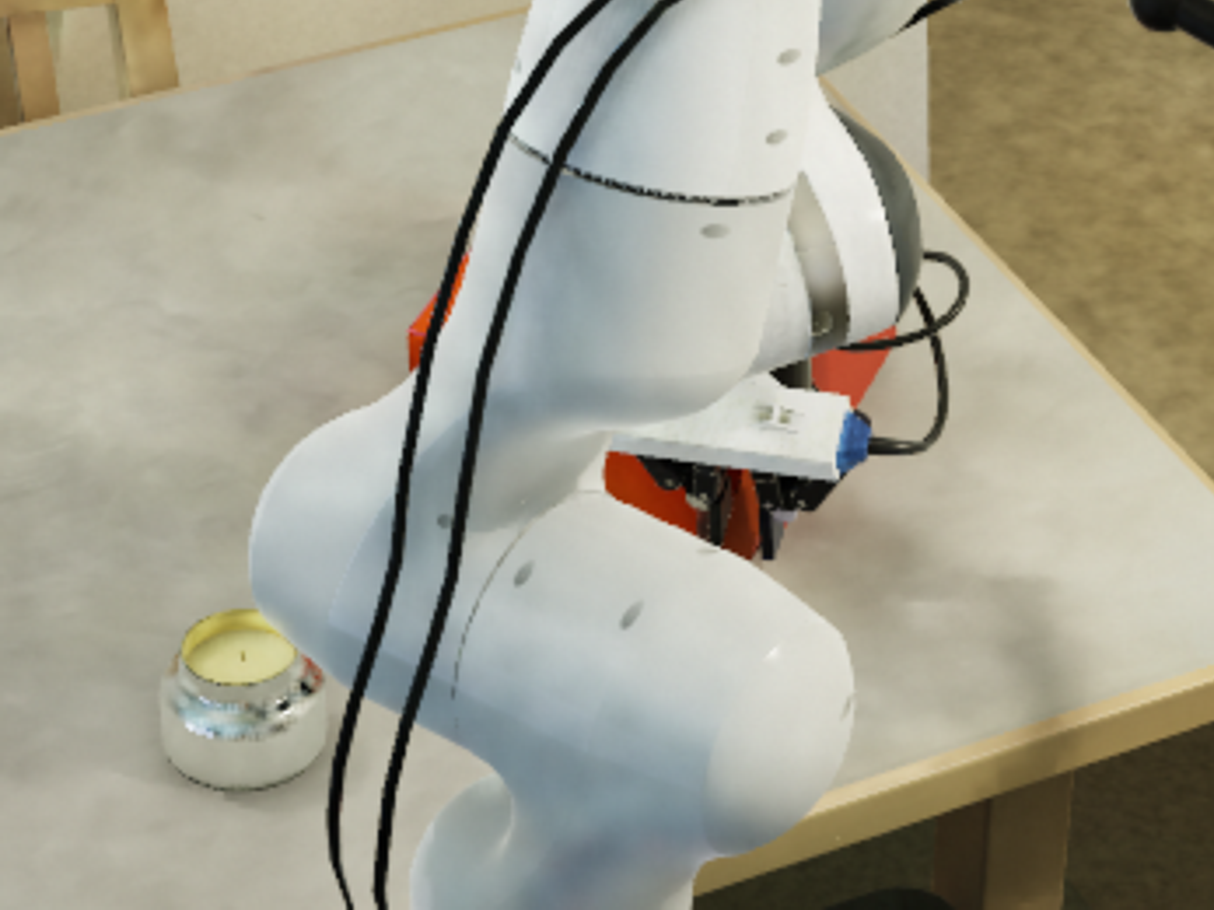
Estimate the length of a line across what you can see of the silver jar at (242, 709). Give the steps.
True size ≈ 9.2 cm
Opposite edges: (235, 609), (249, 790)
Size in pixels = sqrt((249 - 235)^2 + (790 - 609)^2) = 182 px
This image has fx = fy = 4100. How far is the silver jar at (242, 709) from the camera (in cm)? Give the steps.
Distance = focal length * true size / size in pixels = 4100 * 9.2 / 182 = 207.3 cm
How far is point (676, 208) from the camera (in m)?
1.451
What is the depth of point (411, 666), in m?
1.525
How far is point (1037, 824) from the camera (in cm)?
227.5
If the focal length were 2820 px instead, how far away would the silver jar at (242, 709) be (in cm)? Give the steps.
Distance = focal length * true size / size in pixels = 2820 * 9.2 / 182 = 142.5 cm
